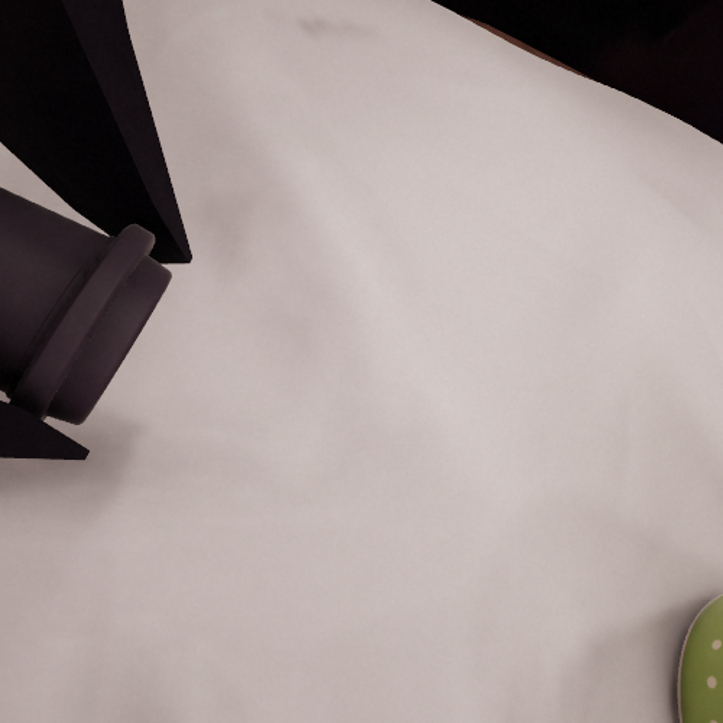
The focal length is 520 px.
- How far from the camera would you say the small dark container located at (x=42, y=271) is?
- 7.1cm.
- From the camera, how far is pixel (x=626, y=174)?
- 24.7cm.
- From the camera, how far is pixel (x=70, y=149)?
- 7.8cm.
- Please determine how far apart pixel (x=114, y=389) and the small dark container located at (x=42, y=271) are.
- 7.3cm.
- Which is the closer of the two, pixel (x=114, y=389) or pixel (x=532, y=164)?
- Pixel (x=114, y=389).
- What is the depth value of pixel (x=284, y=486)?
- 13.6cm.
